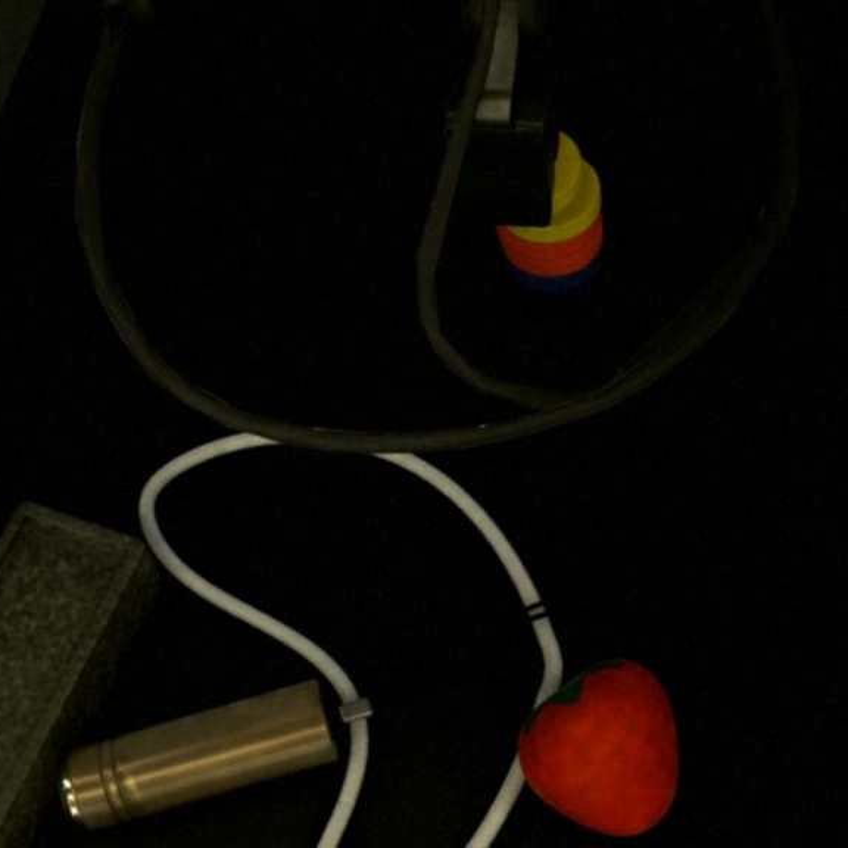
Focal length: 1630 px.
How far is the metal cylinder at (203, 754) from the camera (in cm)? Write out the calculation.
Actual size ≈ 8.8 cm
Edge pixels: (60, 796), (335, 716)
Apparent size = √((335 − 60)² + (796 − 716)²) = 286 px
Depth = focal length × actual size / apparent size = 1630 × 8.8 / 286 = 50.2 cm
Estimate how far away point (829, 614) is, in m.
0.51
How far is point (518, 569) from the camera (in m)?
0.53
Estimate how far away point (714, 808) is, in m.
0.48
